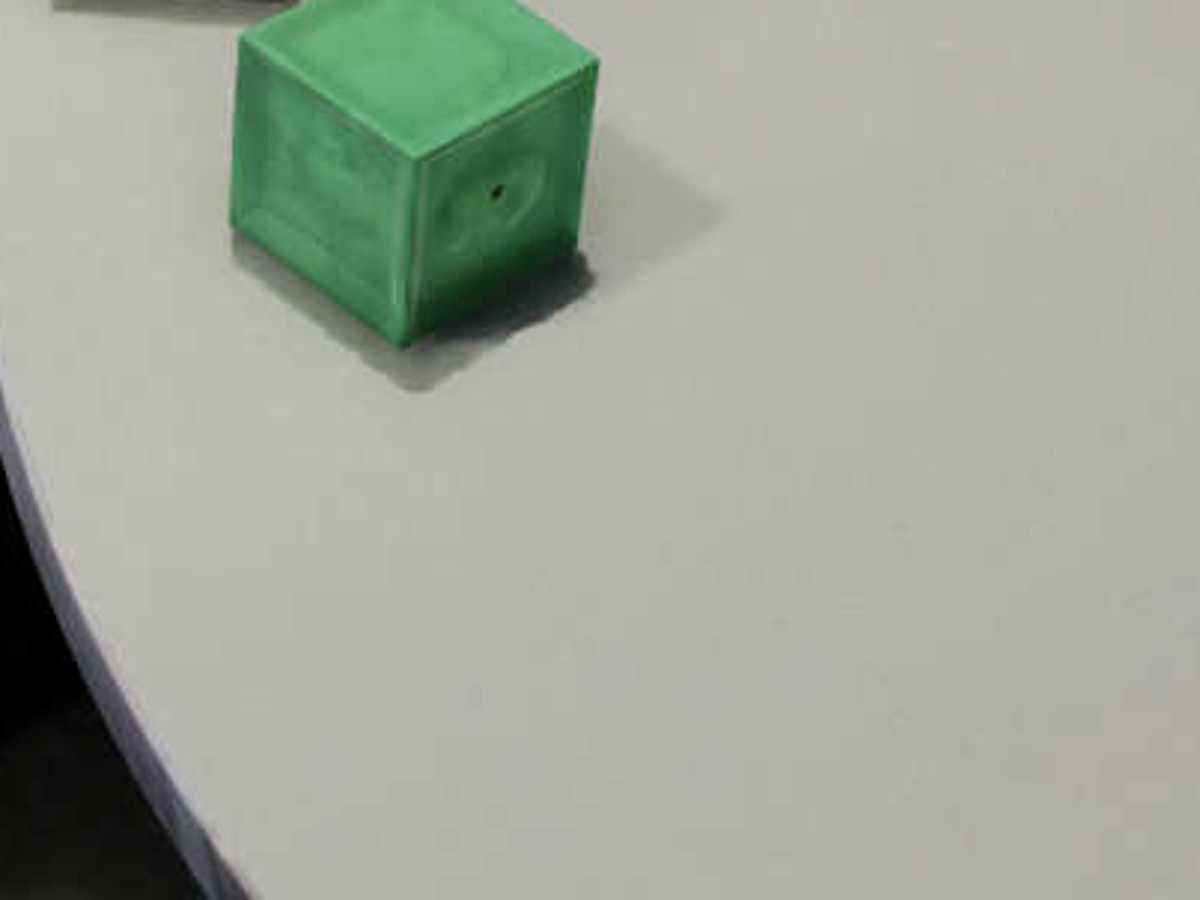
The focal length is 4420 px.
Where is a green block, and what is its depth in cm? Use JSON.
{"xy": [349, 144], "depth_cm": 91.2}
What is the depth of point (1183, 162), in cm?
101.4
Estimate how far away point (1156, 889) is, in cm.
83.7
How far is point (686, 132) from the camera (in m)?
0.997
